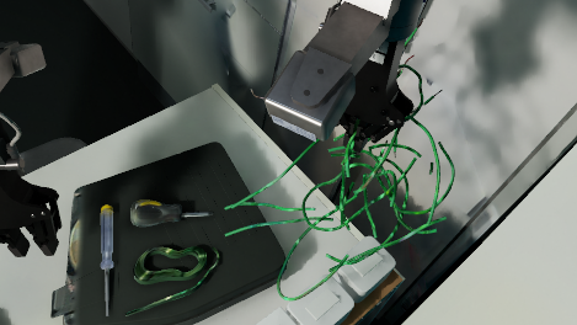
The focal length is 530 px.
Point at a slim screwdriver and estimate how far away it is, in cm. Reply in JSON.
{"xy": [105, 243], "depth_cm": 63.2}
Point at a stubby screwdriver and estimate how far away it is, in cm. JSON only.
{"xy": [143, 207], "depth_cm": 64.9}
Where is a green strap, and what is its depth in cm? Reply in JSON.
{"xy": [142, 271], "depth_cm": 62.5}
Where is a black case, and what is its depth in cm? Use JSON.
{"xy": [80, 309], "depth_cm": 59.5}
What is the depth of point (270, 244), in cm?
69.8
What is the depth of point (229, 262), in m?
0.67
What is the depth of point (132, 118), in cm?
169.0
